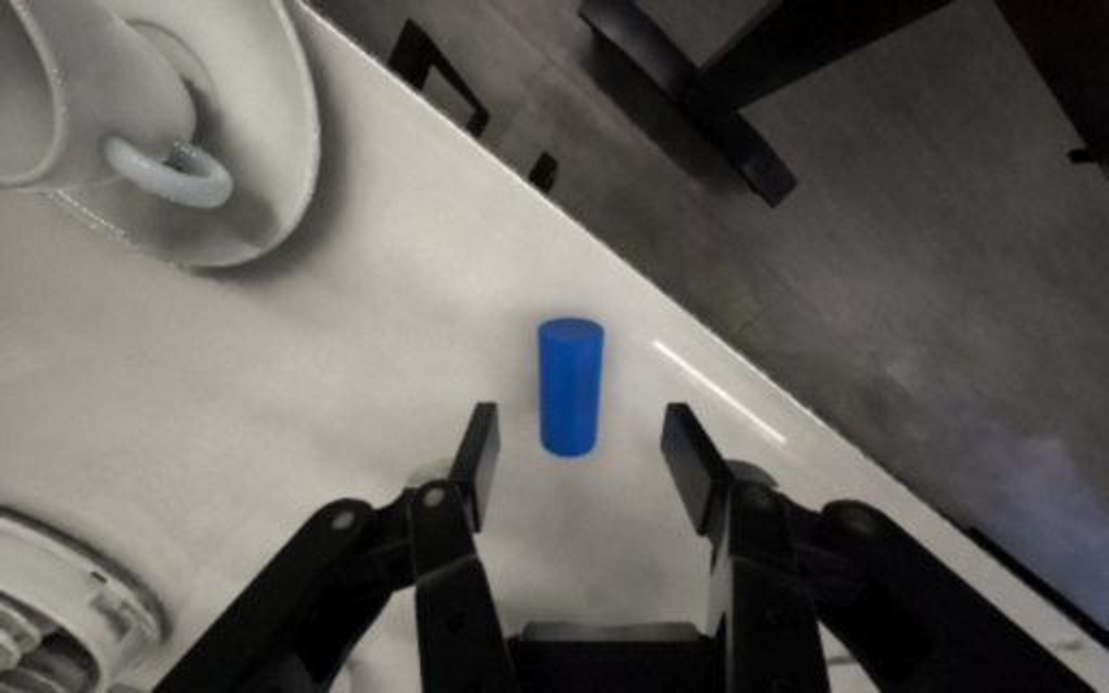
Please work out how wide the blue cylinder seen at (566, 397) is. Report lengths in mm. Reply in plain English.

About 27 mm across.

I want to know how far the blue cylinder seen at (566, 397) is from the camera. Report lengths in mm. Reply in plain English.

142 mm.

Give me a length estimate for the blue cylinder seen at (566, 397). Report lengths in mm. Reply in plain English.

I make the blue cylinder seen at (566, 397) about 65 mm.

